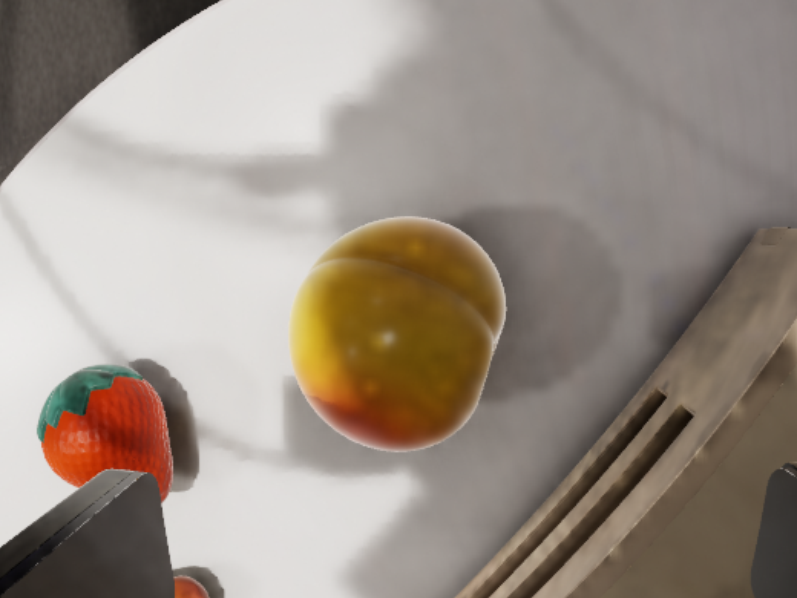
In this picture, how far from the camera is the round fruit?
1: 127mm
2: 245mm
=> 1
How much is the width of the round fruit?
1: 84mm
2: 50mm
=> 2
